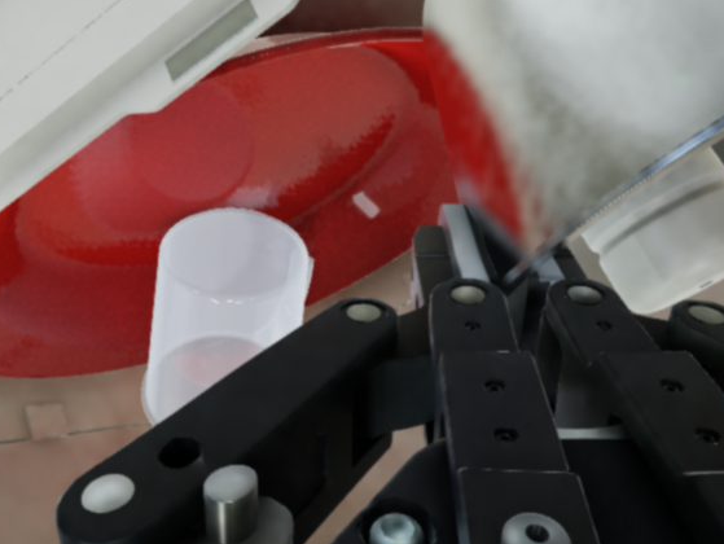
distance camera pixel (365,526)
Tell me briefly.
9.1 cm.
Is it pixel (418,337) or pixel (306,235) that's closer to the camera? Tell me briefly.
That's pixel (418,337).
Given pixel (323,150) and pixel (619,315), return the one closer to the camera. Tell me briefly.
The nearer one is pixel (619,315).
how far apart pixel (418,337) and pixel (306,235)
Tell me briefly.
About 29.8 cm, straight-line.
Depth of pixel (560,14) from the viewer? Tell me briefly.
About 13.1 cm from the camera.
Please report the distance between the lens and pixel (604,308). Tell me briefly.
Close to 12.5 cm.
